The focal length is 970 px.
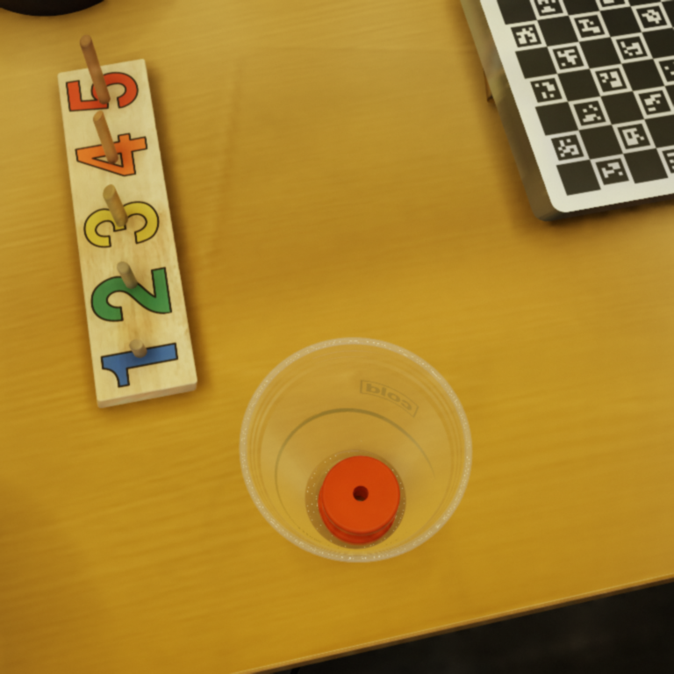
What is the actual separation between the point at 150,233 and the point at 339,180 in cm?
11.3

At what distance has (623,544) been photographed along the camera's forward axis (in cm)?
48.4

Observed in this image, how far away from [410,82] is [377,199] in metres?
0.084

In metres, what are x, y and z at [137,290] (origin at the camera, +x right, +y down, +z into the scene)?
(-0.109, -0.026, 0.527)

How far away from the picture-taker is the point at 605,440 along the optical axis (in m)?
0.504

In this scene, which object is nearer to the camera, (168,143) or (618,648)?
(168,143)

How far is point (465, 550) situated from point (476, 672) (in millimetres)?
1008

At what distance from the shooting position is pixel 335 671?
55.50 inches

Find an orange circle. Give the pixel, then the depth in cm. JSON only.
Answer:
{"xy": [380, 498], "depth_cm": 46.2}

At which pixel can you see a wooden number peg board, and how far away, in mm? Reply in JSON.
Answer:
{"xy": [142, 340], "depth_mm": 516}

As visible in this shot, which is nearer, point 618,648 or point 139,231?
point 139,231

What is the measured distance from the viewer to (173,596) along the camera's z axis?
0.478m

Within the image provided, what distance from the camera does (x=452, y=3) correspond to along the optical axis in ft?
1.999

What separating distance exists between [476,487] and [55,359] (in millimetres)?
235

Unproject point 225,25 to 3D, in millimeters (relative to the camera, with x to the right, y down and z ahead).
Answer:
(-70, -196, 606)

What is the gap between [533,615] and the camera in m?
1.435

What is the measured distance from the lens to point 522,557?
0.482 m

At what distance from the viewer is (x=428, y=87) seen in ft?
1.923

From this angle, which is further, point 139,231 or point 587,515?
point 139,231
